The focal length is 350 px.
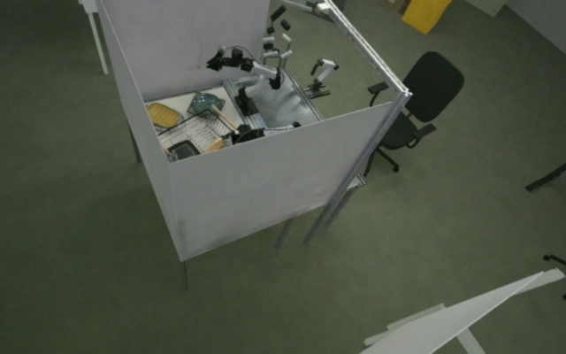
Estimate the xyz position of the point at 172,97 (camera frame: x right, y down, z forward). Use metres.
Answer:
(-0.804, -0.578, 2.538)

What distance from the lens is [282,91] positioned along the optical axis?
280.0 cm

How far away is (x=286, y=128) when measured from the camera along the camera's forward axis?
6.598ft

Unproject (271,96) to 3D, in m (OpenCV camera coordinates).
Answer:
(-0.087, -0.631, 2.743)

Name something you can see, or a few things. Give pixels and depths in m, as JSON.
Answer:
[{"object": "yellow plate", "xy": [157, 112], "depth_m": 2.399}]

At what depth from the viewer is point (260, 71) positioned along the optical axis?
2.323m

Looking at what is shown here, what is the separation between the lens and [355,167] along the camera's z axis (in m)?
1.988

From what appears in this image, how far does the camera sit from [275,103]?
271.4 cm

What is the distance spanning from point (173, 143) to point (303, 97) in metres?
1.116

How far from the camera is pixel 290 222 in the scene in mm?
2424

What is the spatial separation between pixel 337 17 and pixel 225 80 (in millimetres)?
1238

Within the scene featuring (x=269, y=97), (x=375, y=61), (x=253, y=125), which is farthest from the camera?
(x=269, y=97)

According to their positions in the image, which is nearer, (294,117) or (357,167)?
(357,167)

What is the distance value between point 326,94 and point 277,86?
652 mm

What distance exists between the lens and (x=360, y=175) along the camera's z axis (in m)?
2.502

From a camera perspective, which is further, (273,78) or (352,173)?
(273,78)

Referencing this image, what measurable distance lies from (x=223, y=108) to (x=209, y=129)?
9.18 inches

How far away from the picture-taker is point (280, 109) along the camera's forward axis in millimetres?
2690
